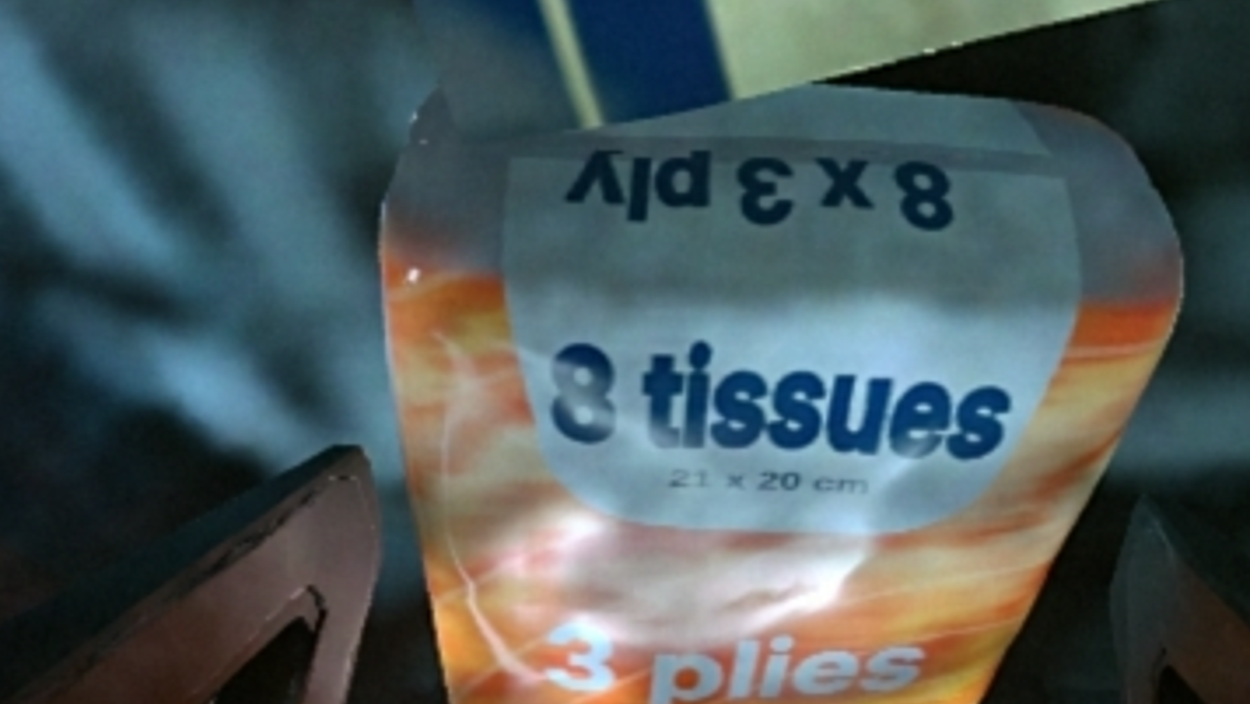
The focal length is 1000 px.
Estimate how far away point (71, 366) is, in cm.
10.5
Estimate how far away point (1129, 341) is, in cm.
6.2
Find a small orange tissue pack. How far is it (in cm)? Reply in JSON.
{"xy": [842, 418], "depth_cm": 6.6}
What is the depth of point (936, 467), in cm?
6.8
